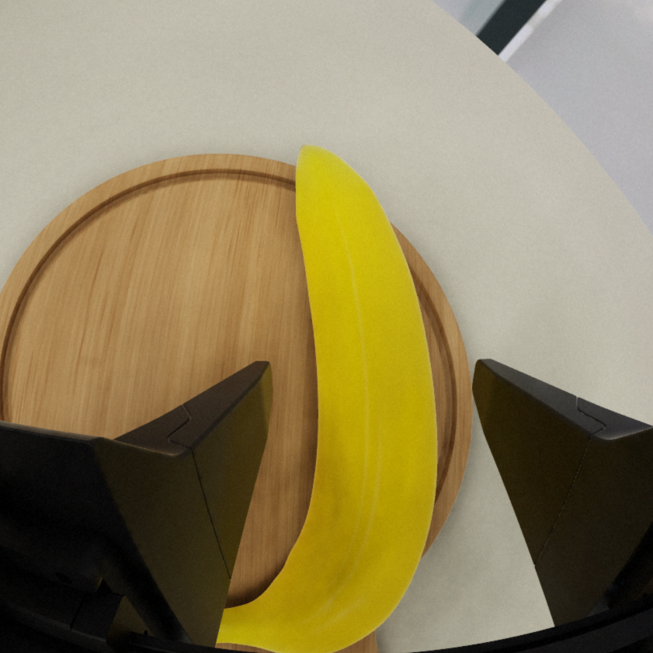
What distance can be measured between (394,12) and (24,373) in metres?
0.329

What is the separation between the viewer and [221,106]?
175 millimetres

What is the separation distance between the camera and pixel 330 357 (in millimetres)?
121

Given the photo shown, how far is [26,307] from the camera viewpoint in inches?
4.65

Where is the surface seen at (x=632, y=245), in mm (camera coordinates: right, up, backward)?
(247, 64, -263)

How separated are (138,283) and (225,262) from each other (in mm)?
32

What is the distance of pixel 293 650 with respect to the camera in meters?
0.090

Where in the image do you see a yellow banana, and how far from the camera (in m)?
(317, 604), 0.091 m

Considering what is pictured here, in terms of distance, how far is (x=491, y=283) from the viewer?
0.196 m

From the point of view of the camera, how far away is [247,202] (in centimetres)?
15.3

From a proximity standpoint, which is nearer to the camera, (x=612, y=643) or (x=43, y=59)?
(x=612, y=643)

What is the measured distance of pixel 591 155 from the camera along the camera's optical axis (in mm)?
281

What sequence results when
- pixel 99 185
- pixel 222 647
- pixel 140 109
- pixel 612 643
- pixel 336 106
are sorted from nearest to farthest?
1. pixel 612 643
2. pixel 222 647
3. pixel 99 185
4. pixel 140 109
5. pixel 336 106

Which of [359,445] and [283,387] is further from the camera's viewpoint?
[283,387]

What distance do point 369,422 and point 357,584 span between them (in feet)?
0.146

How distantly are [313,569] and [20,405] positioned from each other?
10.5 cm

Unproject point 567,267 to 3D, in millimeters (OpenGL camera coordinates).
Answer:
(148, 36, -221)

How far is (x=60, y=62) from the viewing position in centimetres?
15.4
